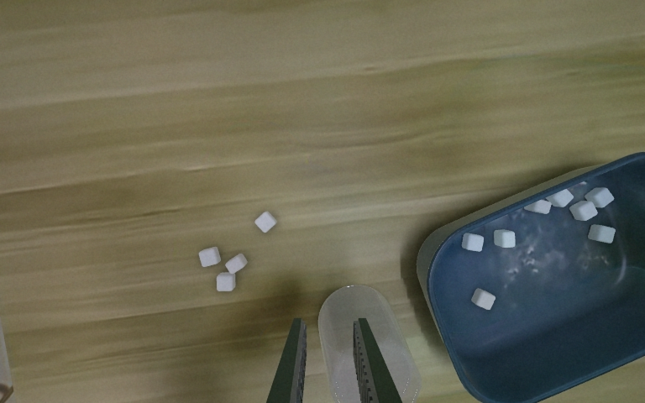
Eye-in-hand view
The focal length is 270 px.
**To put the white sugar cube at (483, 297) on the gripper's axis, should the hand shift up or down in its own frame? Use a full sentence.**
In the tool frame, pointing straight at the white sugar cube at (483, 297) requires the gripper to move down.

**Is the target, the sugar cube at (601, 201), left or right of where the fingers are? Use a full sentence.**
Measured against the claw, the sugar cube at (601, 201) lies right.

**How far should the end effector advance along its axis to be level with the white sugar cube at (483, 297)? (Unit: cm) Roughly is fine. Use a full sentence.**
Ignoring sideways offset, the white sugar cube at (483, 297) is ahead of the fingertips along the gripper's axis by 11 cm.

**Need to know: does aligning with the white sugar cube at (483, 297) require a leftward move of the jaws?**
no

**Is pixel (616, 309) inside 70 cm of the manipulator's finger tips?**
yes

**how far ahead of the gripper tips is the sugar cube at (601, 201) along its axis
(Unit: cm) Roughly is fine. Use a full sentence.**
In the pointing direction, the distance still to close between the jaws and the sugar cube at (601, 201) is 12 cm.

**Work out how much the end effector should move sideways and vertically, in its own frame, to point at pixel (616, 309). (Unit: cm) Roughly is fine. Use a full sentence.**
The sideways and vertical offset from the gripper's axis to pixel (616, 309) is 29 cm right and 4 cm down.

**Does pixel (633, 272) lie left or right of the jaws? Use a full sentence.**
To center on pixel (633, 272), the arm must translate right.

